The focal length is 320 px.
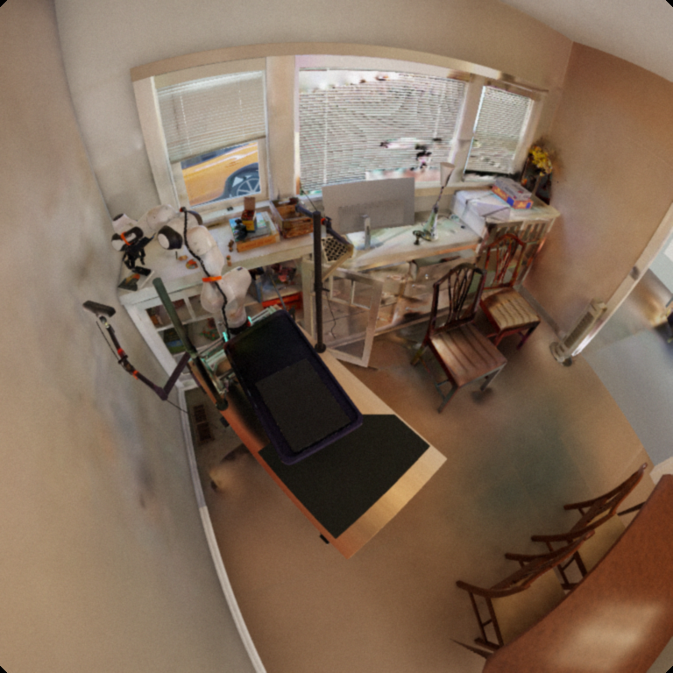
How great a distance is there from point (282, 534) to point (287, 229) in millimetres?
1857

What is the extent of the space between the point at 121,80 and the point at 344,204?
1.519 metres

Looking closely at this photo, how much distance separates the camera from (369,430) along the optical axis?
1352 mm

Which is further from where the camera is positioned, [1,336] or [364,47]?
[364,47]

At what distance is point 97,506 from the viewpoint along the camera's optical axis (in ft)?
2.470

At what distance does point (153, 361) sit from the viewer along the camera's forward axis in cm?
191.2

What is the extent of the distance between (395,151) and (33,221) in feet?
6.939

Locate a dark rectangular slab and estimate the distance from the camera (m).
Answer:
[293,400], 1.176 m

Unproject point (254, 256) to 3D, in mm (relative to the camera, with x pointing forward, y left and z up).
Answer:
(1698, 447, 438)

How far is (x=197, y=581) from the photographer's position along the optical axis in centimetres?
121.0

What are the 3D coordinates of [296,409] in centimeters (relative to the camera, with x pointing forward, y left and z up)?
(115.4, 14.5, -26.6)

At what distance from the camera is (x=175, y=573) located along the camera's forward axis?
104.6 centimetres

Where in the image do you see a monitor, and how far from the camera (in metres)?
[357,219], 2.034 metres

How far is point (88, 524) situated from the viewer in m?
0.658

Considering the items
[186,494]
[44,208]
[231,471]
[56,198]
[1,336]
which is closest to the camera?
[1,336]

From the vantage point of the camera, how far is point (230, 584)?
1.519 metres

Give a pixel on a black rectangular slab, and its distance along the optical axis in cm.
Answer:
(276,339), 137.3 cm

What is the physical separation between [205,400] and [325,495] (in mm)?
1502

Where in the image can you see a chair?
[441, 336]

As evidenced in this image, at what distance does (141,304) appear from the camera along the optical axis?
1626mm

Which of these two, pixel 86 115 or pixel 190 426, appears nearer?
pixel 86 115
